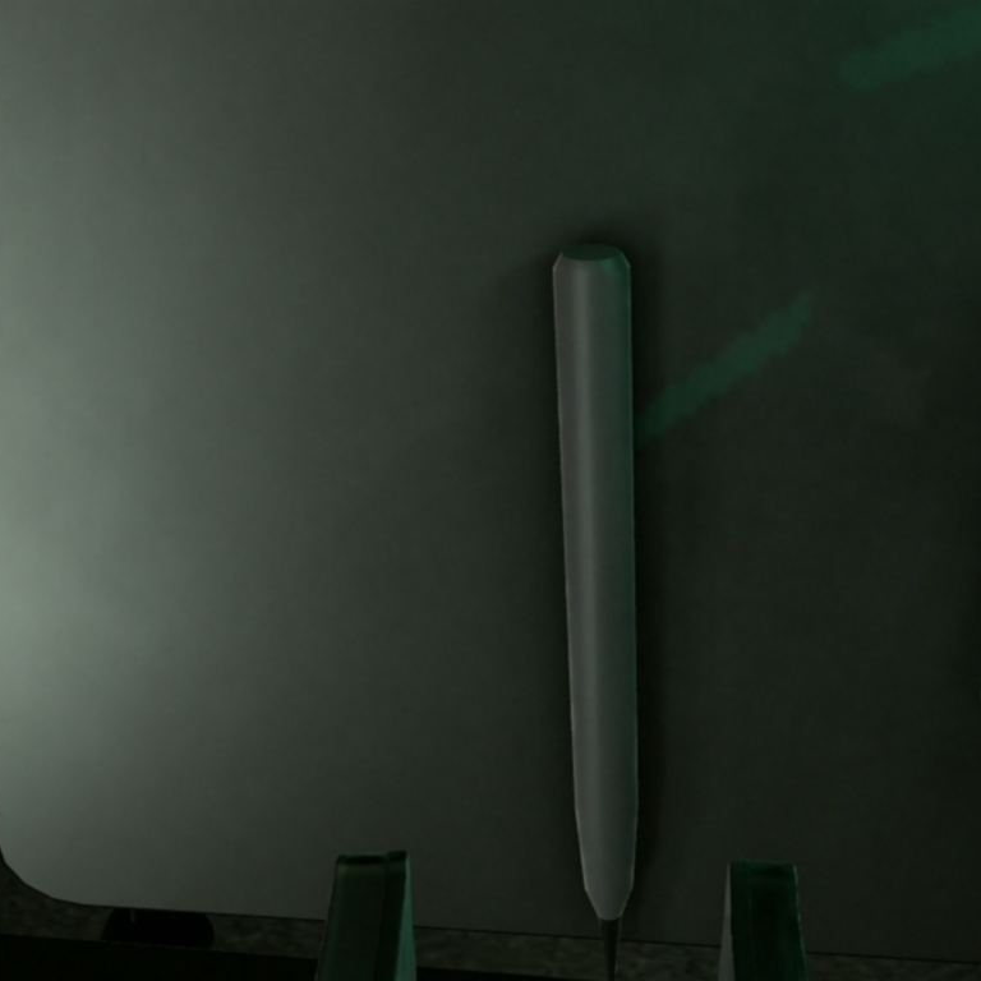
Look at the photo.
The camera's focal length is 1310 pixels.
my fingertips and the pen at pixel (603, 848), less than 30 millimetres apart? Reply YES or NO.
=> NO
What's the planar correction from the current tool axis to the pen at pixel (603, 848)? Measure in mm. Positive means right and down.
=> [3, 34]
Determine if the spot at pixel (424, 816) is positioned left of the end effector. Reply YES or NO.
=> YES
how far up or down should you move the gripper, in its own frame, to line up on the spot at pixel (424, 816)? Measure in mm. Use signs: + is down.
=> 36
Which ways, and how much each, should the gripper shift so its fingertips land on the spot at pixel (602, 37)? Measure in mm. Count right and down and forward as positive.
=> [2, -75, 59]
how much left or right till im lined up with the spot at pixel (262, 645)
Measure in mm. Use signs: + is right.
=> -45
